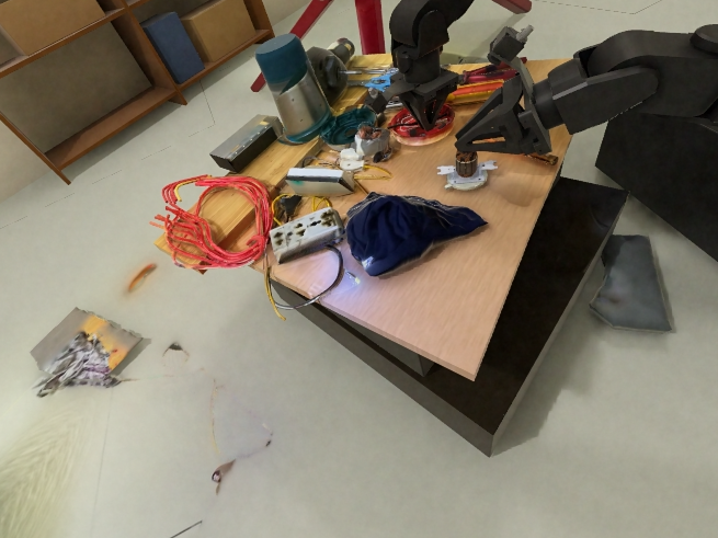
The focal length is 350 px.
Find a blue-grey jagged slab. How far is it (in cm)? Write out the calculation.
Pixel: (641, 311)
Endpoints: (595, 294), (658, 278)
Size in the image = √((658 − 595)² + (294 − 278)²) = 65 px
True size ≈ 10.9 cm
Depth = focal length × true size / size in the image = 350 × 10.9 / 65 = 58.7 cm
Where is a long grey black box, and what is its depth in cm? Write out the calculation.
Pixel: (229, 153)
Endpoints: (219, 167), (278, 118)
Size in the image = √((278 − 219)² + (167 − 118)²) = 77 px
True size ≈ 16.4 cm
Depth = focal length × true size / size in the image = 350 × 16.4 / 77 = 74.5 cm
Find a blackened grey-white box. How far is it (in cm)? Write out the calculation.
Pixel: (288, 243)
Endpoints: (273, 248), (341, 220)
Size in the image = √((341 − 273)² + (248 − 220)²) = 74 px
True size ≈ 11.0 cm
Depth = focal length × true size / size in the image = 350 × 11.0 / 74 = 52.0 cm
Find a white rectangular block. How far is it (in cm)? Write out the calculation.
Pixel: (303, 184)
Endpoints: (285, 180), (351, 180)
Size in the image = 351 − 285 = 66 px
True size ≈ 11.6 cm
Depth = focal length × true size / size in the image = 350 × 11.6 / 66 = 61.5 cm
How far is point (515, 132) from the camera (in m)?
0.415
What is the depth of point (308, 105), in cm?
66.7
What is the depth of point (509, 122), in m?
0.409
